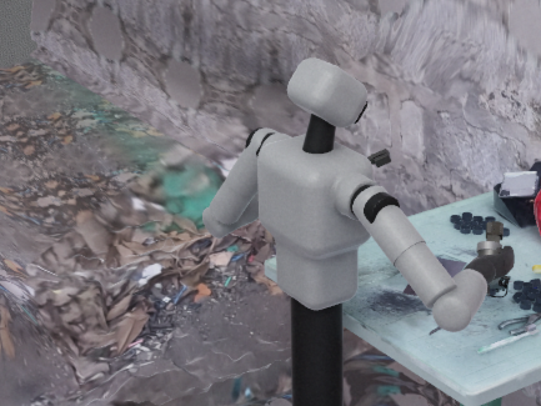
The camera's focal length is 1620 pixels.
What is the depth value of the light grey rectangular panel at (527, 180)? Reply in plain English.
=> From the lens, the light grey rectangular panel at (527, 180) is about 4.5 meters away.
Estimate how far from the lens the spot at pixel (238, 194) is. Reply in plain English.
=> From the look of it, the spot at pixel (238, 194) is 4.1 meters from the camera.
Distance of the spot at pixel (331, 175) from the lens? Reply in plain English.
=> In camera coordinates, the spot at pixel (331, 175) has a depth of 3.7 meters.
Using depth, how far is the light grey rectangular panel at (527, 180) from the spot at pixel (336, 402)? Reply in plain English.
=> The estimated distance from the spot at pixel (336, 402) to the light grey rectangular panel at (527, 180) is 0.9 meters.
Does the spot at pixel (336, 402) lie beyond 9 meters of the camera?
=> no
